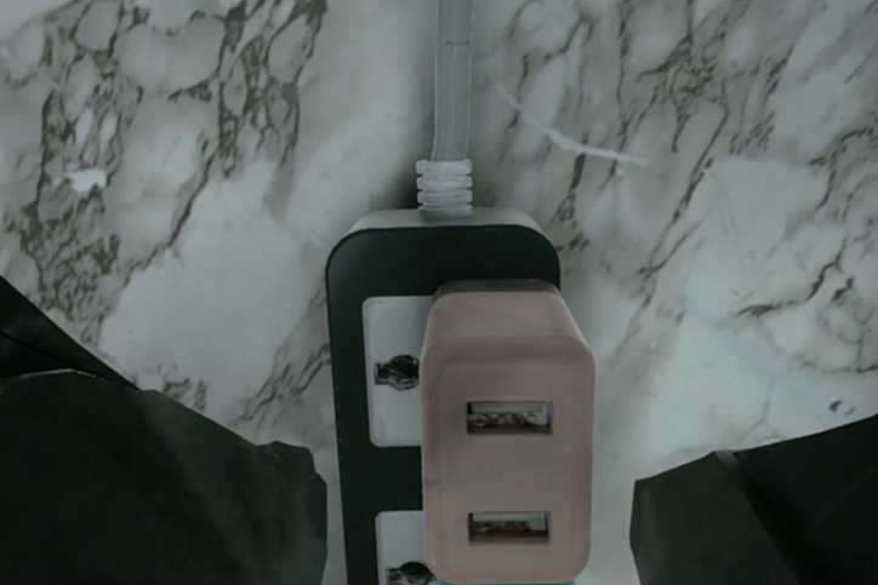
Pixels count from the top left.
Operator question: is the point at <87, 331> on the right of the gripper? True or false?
false
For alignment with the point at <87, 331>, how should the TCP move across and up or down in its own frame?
0.099 metres left, then 0.017 metres down
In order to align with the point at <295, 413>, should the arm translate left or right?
left
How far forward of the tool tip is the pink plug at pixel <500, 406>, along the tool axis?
0.007 metres
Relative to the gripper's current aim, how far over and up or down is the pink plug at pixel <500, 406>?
0.001 metres right, then 0.006 metres up
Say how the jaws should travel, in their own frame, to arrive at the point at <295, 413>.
0.048 metres left, then 0.039 metres down, then 0.077 metres forward
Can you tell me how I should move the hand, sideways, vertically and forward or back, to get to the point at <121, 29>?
0.083 metres left, then 0.054 metres up, then 0.092 metres forward
